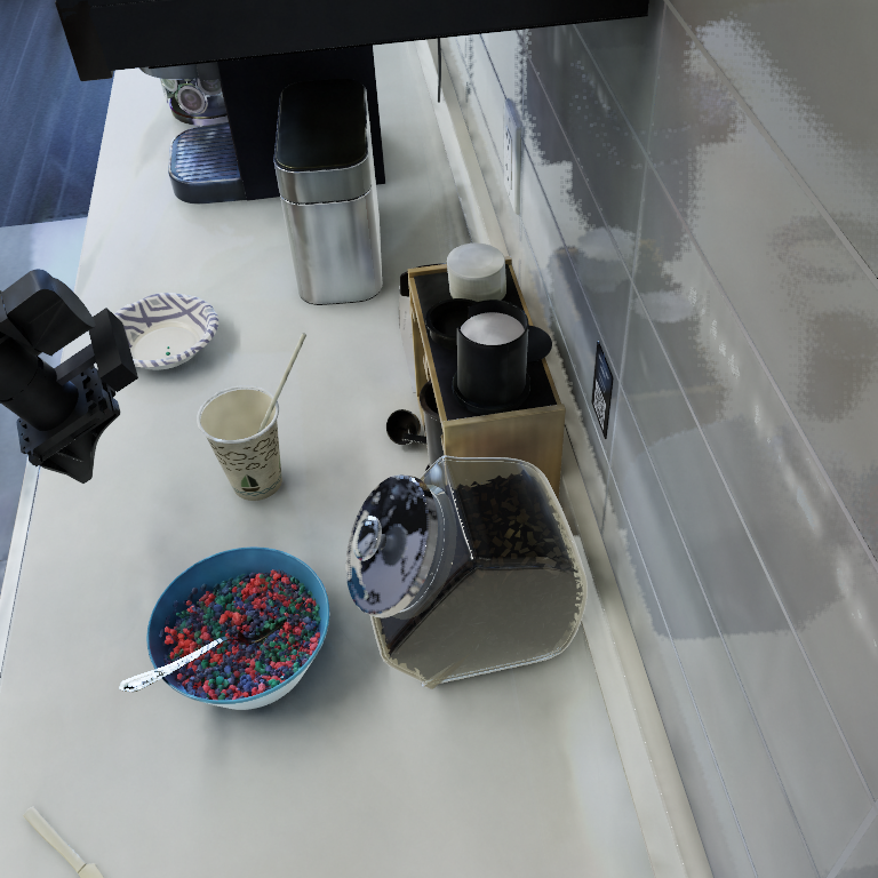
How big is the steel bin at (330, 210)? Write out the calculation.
Actual span ≈ 31.4 cm
Opposite edges: (315, 80), (338, 303)
Span in the image = sqrt((338 - 315)^2 + (303 - 80)^2) = 224 px
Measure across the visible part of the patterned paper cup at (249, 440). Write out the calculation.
Actual span ≈ 7.7 cm
Opposite edges: (217, 459), (277, 425)
Span in the image = sqrt((277 - 217)^2 + (459 - 425)^2) = 69 px
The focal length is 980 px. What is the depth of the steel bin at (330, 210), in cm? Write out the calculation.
Distance = focal length * actual span / span in the image = 980 * 31.4 / 224 = 137.4 cm
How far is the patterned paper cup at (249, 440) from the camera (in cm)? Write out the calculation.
Distance = focal length * actual span / span in the image = 980 * 7.7 / 69 = 109.4 cm
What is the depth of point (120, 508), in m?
1.129
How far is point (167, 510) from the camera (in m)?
1.123
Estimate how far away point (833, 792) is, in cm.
49.0
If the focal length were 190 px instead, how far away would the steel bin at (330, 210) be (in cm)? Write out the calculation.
Distance = focal length * actual span / span in the image = 190 * 31.4 / 224 = 26.6 cm
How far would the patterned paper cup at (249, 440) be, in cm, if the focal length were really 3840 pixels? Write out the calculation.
Distance = focal length * actual span / span in the image = 3840 * 7.7 / 69 = 428.5 cm
